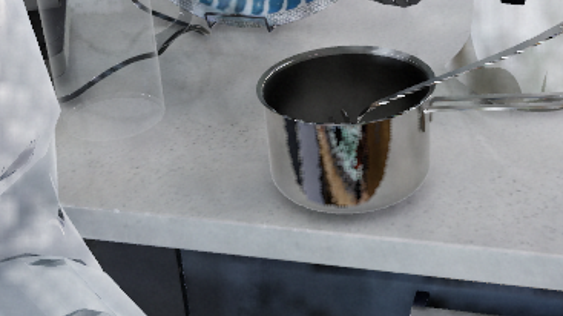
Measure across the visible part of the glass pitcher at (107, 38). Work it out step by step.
Physical size ≈ 15.8 cm
Endpoints: (47, 53), (191, 18)
Size in the image = √((191 - 47)² + (53 - 18)²) = 148 px
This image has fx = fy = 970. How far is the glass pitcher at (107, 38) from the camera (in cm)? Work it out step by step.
Depth = focal length · physical size / size in the image = 970 · 15.8 / 148 = 103.6 cm
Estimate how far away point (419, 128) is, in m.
0.899
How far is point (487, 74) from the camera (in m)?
1.083
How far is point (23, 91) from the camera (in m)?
0.343
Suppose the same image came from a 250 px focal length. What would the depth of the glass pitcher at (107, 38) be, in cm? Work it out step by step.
Depth = focal length · physical size / size in the image = 250 · 15.8 / 148 = 26.7 cm
